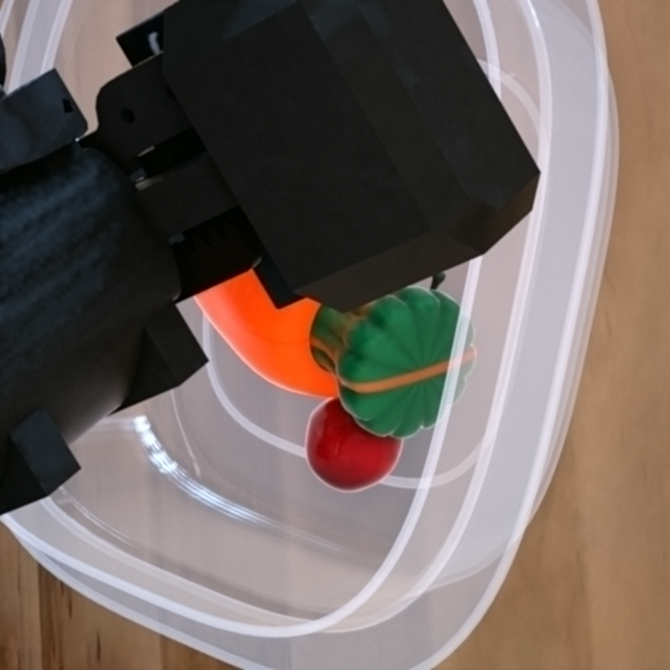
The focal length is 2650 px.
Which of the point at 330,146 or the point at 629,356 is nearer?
the point at 330,146

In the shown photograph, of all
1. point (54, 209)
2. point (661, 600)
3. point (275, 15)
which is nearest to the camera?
point (275, 15)

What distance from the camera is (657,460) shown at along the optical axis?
55.7 cm

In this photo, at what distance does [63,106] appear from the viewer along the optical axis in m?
0.471

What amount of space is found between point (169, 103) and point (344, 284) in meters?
0.047

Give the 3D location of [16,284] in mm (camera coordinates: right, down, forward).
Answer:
(-54, -8, 449)

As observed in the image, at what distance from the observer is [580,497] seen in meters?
0.571

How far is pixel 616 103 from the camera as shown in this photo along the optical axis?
0.569 m

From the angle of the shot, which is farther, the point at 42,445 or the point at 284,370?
the point at 284,370

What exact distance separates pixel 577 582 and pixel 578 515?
14mm

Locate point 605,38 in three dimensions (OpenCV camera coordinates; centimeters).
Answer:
(5.8, -6.4, 57.1)

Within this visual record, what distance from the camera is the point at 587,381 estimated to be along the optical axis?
1.873 feet

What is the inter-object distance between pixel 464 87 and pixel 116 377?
0.270ft

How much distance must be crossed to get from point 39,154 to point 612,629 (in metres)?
0.177

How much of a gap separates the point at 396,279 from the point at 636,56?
13.3 cm

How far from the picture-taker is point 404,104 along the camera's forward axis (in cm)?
43.4

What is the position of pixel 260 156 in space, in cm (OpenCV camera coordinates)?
(-1.3, -3.0, 44.8)

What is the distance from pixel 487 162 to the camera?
0.444 m

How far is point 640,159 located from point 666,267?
24 mm

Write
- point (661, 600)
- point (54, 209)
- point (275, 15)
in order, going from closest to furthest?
point (275, 15) < point (54, 209) < point (661, 600)

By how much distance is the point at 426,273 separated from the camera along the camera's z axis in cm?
45.2

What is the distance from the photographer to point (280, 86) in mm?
439

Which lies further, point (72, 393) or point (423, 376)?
point (423, 376)
